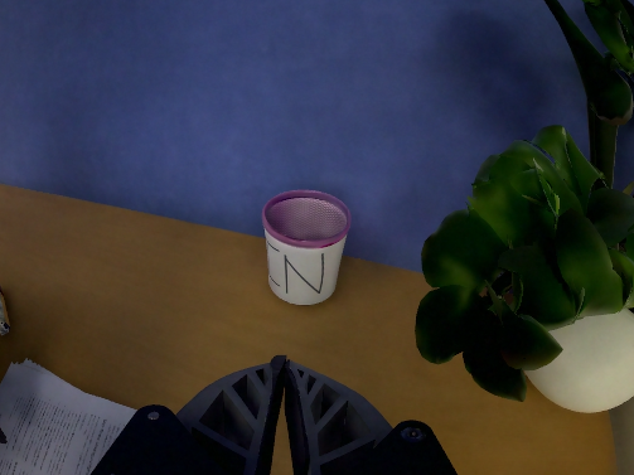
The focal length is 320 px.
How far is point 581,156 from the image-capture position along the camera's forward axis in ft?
0.357

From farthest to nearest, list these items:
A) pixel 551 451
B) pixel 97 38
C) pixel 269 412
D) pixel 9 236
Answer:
pixel 9 236 → pixel 97 38 → pixel 551 451 → pixel 269 412

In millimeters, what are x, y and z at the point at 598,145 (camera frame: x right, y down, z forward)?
(200, -68, 163)

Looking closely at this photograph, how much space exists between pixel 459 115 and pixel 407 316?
22.3 cm

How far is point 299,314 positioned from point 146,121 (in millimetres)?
315

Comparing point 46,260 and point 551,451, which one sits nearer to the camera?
point 551,451

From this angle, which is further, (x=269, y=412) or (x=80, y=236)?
(x=80, y=236)

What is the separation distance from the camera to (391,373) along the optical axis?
0.291 meters

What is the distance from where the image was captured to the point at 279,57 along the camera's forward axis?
29.2 cm

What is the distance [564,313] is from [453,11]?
0.919 ft

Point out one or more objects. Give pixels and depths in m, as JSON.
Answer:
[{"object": "purple-rimmed container", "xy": [301, 228], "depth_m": 0.381}]

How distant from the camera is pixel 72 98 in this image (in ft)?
1.201

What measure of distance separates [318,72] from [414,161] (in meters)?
0.134

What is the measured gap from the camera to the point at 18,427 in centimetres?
17.8

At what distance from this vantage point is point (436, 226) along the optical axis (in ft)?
1.190

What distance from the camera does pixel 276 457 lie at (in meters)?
0.219

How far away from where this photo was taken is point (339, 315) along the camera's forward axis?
1.129 feet

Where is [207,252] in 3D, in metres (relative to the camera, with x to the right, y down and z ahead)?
(-0.143, 0.019, 0.406)
